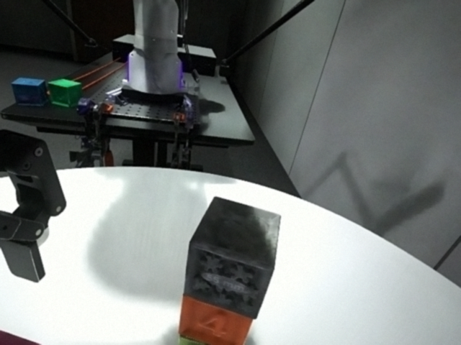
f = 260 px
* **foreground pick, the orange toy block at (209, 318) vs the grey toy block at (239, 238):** the grey toy block
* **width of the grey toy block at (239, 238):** 54 millimetres
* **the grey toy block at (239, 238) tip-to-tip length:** 75 millimetres
